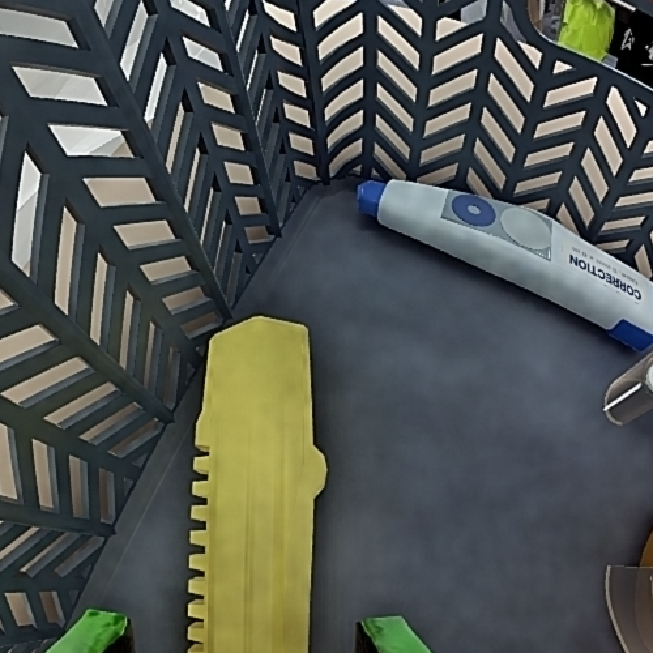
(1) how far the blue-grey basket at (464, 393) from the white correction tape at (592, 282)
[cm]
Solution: 5.3cm.
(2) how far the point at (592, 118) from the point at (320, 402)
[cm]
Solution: 11.4cm.
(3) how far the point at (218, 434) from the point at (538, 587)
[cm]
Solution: 8.8cm.
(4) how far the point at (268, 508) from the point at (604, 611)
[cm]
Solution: 9.7cm.
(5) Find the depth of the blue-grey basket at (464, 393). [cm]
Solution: 10.2cm.
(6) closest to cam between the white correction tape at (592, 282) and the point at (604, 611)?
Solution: The point at (604, 611).
